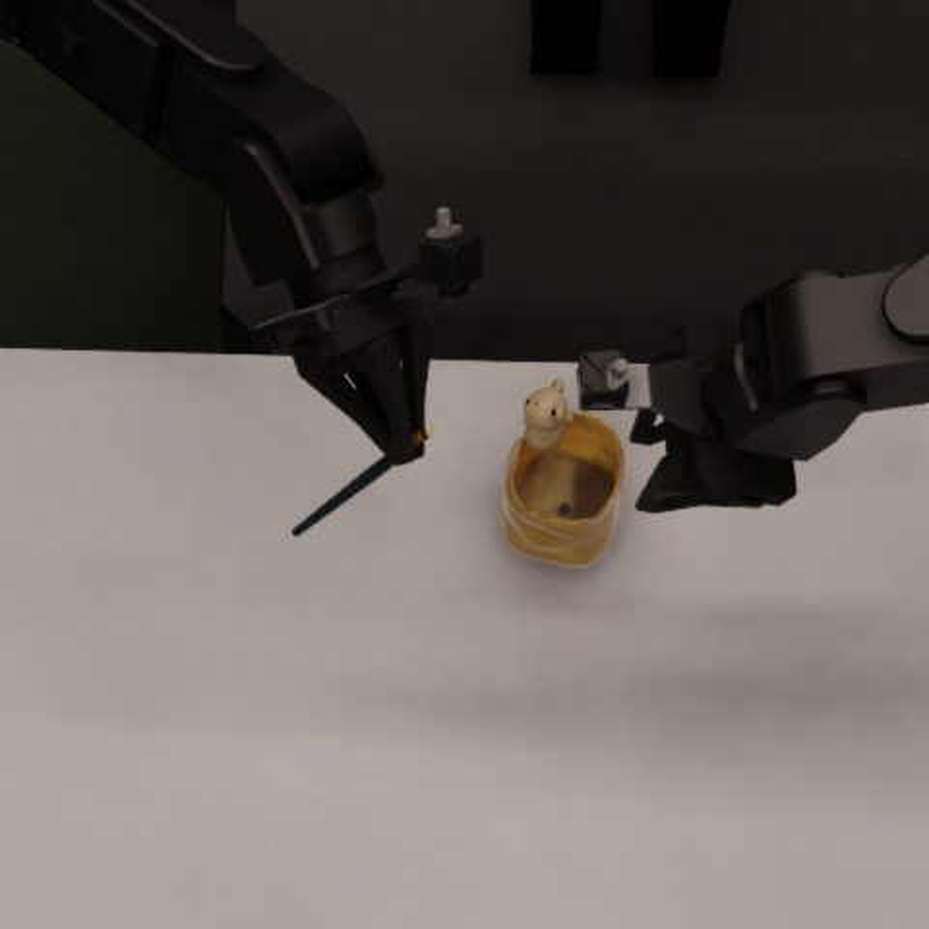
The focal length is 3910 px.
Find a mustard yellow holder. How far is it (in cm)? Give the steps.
Location: (564, 442)
Endpoints: (551, 562), (573, 412)
Apparent size = √((573 − 551)² + (562 − 412)²) = 152 px
Physical size ≈ 9.6 cm
Depth = focal length × physical size ÷ apparent size = 3910 × 9.6 ÷ 152 = 246.9 cm
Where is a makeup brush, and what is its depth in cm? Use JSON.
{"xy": [372, 471], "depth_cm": 219.1}
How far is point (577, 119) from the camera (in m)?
2.99
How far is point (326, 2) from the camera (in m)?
3.03
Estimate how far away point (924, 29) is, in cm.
301.5
